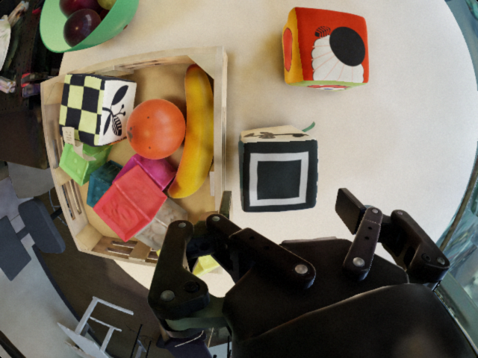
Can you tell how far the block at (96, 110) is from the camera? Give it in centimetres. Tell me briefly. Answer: Depth: 17.0 cm.
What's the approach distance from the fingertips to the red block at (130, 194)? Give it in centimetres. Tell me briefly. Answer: Roughly 1.2 cm.
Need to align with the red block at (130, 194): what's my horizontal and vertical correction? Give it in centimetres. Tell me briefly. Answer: 14.8 cm to the left and 0.9 cm down, roughly.
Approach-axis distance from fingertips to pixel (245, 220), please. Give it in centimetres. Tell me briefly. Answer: Estimated 11.3 cm.
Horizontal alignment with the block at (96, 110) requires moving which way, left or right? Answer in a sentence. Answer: I'd say left.
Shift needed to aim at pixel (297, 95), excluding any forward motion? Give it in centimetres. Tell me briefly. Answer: Roughly 3.6 cm to the right and 8.4 cm up.
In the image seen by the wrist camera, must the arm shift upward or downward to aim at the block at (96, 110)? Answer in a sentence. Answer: Shift up, then it points at the block at (96, 110).
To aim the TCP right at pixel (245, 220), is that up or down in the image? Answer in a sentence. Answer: Shift down, then it points at pixel (245, 220).
